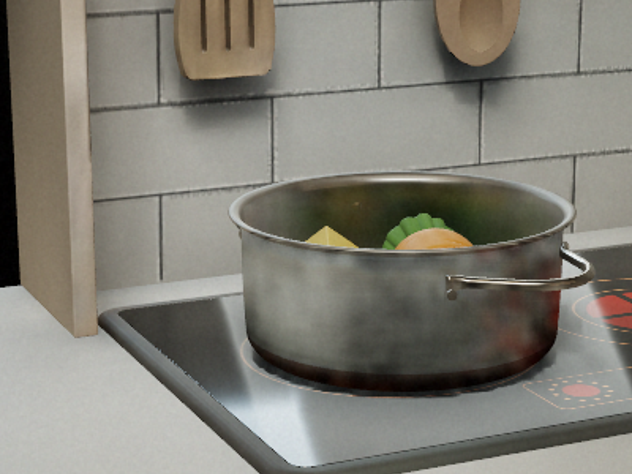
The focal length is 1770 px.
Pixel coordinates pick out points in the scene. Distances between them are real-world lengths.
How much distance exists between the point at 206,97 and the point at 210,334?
117 mm

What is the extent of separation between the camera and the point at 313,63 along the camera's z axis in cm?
74.4

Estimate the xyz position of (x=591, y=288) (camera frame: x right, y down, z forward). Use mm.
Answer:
(111, 21, 713)

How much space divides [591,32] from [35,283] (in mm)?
273

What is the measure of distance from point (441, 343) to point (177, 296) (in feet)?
0.563

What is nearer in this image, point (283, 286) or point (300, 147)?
point (283, 286)

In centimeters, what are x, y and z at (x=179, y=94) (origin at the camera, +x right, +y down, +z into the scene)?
(-5.6, -5.8, 72.3)

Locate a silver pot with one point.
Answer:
[297, 329]

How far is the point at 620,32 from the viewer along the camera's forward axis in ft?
2.625

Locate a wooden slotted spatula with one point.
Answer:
[209, 19]

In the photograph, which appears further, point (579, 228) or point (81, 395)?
point (579, 228)

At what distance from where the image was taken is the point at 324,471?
0.525 m

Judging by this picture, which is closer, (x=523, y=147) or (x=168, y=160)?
(x=168, y=160)

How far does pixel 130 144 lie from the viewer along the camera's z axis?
2.360 feet

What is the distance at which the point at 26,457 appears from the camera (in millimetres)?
547

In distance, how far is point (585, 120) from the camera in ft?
2.635

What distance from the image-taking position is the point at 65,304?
671 millimetres

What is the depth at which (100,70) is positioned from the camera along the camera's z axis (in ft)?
2.321

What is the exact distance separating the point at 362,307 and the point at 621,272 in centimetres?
19.5
